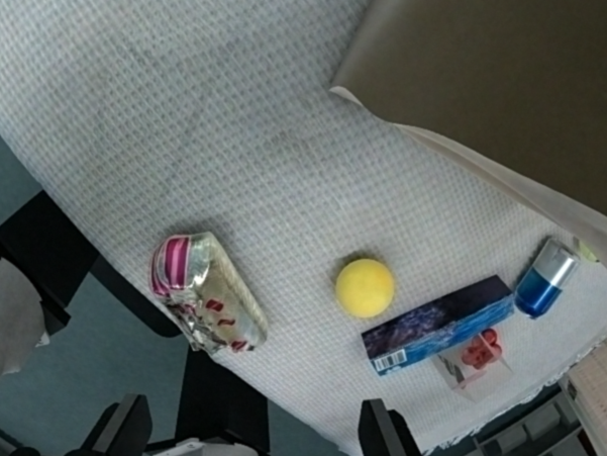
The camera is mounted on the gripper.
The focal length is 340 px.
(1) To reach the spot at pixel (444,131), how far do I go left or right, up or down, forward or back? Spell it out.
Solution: seven centimetres to the right, then eleven centimetres up, then one centimetre forward
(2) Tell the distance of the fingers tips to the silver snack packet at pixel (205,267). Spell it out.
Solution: eighteen centimetres
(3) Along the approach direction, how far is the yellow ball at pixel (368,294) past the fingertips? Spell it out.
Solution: twenty centimetres
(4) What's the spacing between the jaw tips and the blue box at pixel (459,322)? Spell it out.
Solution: thirty-five centimetres
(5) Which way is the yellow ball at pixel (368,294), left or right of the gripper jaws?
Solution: right
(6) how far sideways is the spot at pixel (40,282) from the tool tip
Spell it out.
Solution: thirty centimetres to the left
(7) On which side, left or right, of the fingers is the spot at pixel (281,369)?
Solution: right
